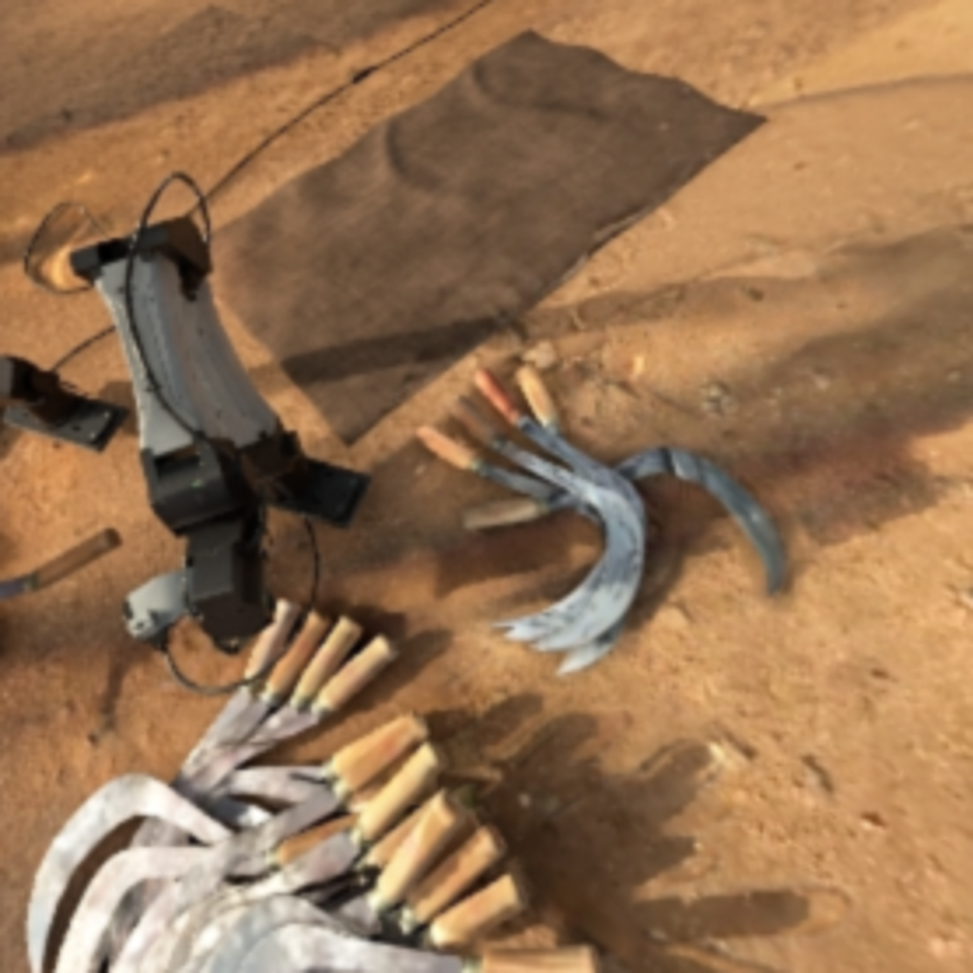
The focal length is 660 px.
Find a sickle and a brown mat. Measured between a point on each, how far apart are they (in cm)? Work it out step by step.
Sickle: at (358, 670), depth ≈ 78.5 cm
Brown mat: at (498, 239), depth ≈ 116.9 cm
Offset across the image ≈ 62.9 cm
Depth offset = 116.9 − 78.5 = 38.4 cm
Straight-line distance = √(offset across the image² + depth offset²) = √(62.9² + 38.4²) = 73.7 cm
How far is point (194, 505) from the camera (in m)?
0.575
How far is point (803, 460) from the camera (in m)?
0.841
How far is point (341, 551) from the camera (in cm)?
90.9
